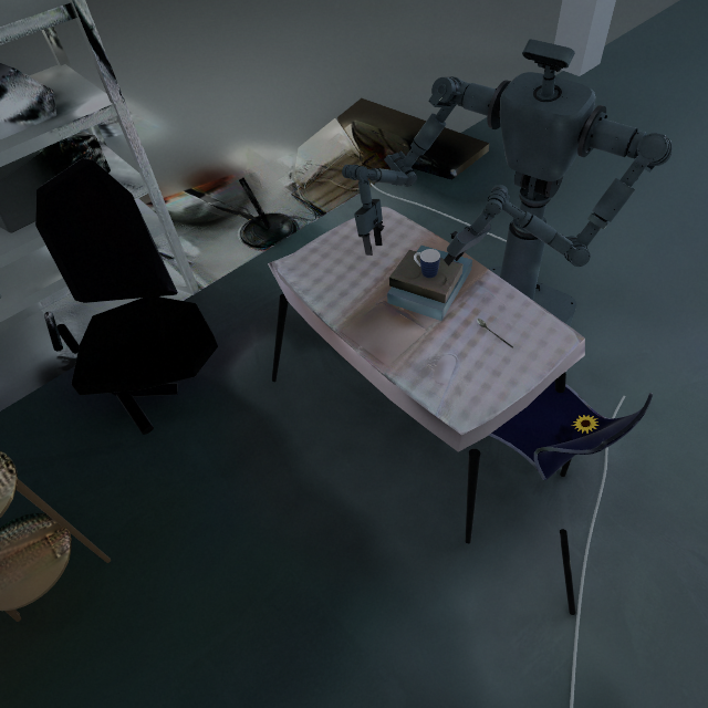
From the viewpoint, the office chair at pixel [149, 333] is farther than the wooden furniture at pixel [48, 549] by approximately 0.49 meters.
The nearer to the camera, of the black disc at pixel [268, 236] and the dark blue chair at pixel [532, 433], is the dark blue chair.
Measured from the camera, pixel [128, 292] is 2.79 meters away.
The scene depth at the brown-grey box at pixel [417, 282] is 2.26 meters.
The front-to-back separation from the blue mug at pixel [431, 261] back to pixel [324, 413] is 0.68 meters.
